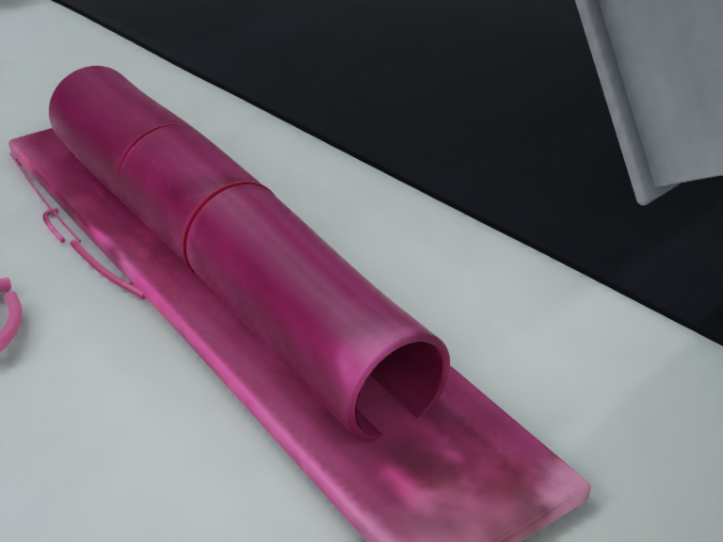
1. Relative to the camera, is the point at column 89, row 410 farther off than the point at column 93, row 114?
No.
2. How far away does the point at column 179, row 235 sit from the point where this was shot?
It's 26 centimeters away.
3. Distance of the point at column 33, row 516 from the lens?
Around 21 centimeters.
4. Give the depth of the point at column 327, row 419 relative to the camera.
Close to 23 centimeters.
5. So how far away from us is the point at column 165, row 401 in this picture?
Close to 24 centimeters.
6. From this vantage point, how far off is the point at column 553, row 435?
Around 23 centimeters.
